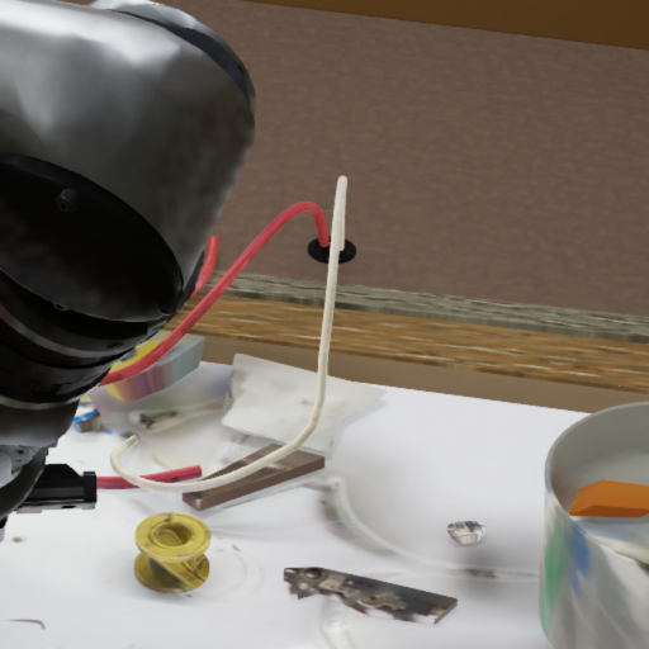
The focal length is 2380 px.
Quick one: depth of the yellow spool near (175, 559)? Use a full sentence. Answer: The yellow spool near (175, 559) is at a depth of 96 cm.
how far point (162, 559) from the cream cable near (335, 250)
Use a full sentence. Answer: Between point (162, 559) and the cream cable near (335, 250), the distance is 15 cm.
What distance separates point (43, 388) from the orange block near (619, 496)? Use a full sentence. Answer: From point (43, 388) to the orange block near (619, 496) it is 31 cm.
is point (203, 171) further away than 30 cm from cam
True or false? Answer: True
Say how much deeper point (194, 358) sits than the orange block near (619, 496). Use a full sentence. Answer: With the orange block near (619, 496) set to zero depth, point (194, 358) sits at 16 cm.
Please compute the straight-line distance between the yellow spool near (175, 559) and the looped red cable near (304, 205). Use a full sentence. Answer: A string stretched from the yellow spool near (175, 559) to the looped red cable near (304, 205) would measure 22 cm.
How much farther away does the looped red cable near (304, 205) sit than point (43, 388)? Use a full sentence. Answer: With point (43, 388) set to zero depth, the looped red cable near (304, 205) sits at 40 cm.
